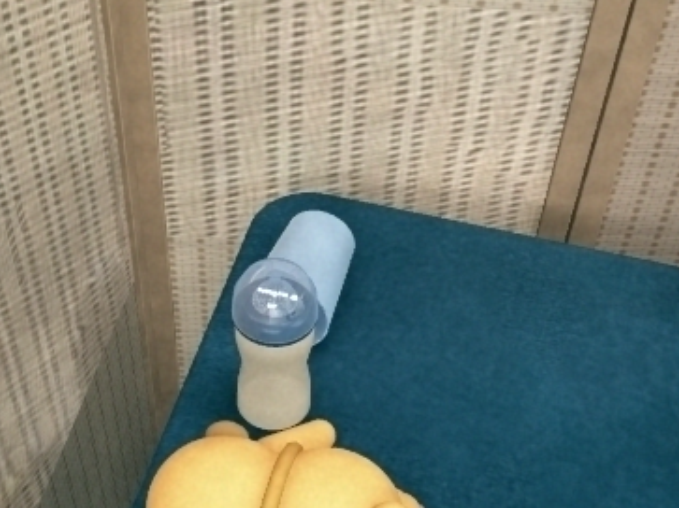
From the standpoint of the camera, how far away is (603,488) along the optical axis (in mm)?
859

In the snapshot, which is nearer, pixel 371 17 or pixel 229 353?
pixel 229 353

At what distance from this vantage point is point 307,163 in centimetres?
117.8

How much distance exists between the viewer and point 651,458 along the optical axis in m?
0.880

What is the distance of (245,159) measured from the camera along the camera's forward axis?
1176 millimetres

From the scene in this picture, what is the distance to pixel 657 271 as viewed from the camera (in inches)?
40.04

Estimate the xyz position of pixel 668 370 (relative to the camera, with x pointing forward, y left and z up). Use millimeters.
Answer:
(940, -265, -94)

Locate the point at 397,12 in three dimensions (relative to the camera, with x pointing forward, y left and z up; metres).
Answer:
(1.051, -0.051, 0.210)

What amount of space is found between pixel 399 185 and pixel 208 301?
0.899 ft

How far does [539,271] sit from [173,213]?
41.2 cm

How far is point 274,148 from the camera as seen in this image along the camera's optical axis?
3.823 ft

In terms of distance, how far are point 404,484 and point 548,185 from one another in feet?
1.450

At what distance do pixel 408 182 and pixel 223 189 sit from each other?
0.614 feet

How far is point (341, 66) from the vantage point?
43.05 inches

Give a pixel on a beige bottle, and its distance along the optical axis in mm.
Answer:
(275, 312), 785 mm

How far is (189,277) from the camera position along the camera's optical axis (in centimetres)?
130.0
